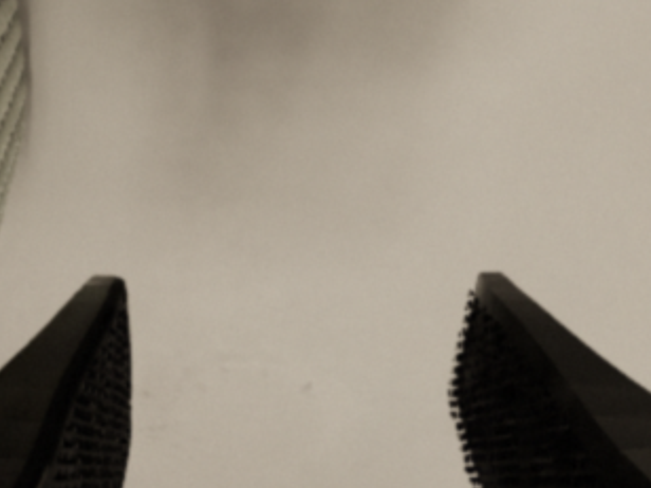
<question>From the camera, how far is point column 265, row 374? I need it in mm. Answer in JSON.</question>
<answer>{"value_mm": 324}</answer>
<question>Point column 474, row 434 and point column 575, row 260: distance? I need it in mm. Answer in JSON.</question>
<answer>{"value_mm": 185}</answer>
<question>Distance of point column 622, row 49 from the lens? I need it in mm. Answer in JSON.</question>
<answer>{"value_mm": 230}</answer>
<question>Point column 474, row 434 — depth? I need it in mm. Answer in JSON.</question>
<answer>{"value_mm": 110}</answer>
<question>What's the z-distance of point column 96, row 457 from the camera? I need it in mm. Answer in JSON.</question>
<answer>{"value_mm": 92}</answer>
<question>Now find how far point column 96, row 457 is from point column 622, row 49. I need it in mm. Answer in JSON.</question>
<answer>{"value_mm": 201}</answer>
<question>Along the viewing direction, how far away is point column 271, row 89? I need it in mm. Answer in JSON.</question>
<answer>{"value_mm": 246}</answer>
